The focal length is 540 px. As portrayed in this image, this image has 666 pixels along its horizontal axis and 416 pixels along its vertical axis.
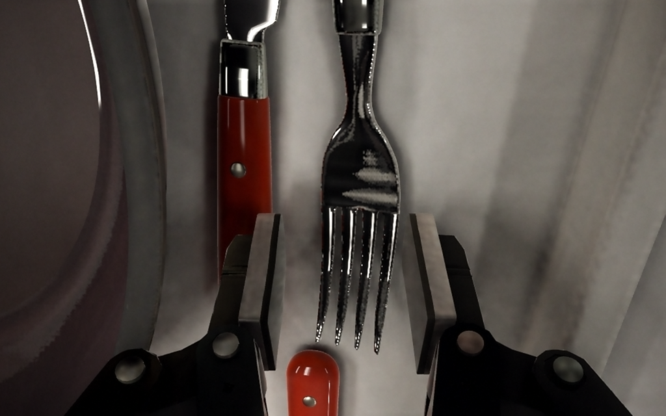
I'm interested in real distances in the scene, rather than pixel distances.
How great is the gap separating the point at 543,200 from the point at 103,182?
0.13 meters

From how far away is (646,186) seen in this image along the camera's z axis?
0.12 m

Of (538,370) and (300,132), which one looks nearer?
(538,370)

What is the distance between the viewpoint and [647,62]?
0.11 meters

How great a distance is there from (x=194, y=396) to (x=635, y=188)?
105 mm

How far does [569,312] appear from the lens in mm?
140

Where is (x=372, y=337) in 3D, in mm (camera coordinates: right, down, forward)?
(14, 44, 183)

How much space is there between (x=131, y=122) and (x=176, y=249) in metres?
0.09

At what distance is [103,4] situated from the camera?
0.09 m

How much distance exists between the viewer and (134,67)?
0.309 ft

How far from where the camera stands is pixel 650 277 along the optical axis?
161mm

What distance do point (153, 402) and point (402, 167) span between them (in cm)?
8.9

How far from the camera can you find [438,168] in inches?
6.00

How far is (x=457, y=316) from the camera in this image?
12.1 centimetres

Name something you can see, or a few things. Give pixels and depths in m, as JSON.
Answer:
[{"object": "fork", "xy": [358, 166], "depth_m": 0.153}]

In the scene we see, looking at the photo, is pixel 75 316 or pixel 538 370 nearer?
pixel 538 370

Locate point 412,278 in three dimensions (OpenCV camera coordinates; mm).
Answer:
(20, 18, 139)

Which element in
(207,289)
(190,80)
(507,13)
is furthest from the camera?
(207,289)
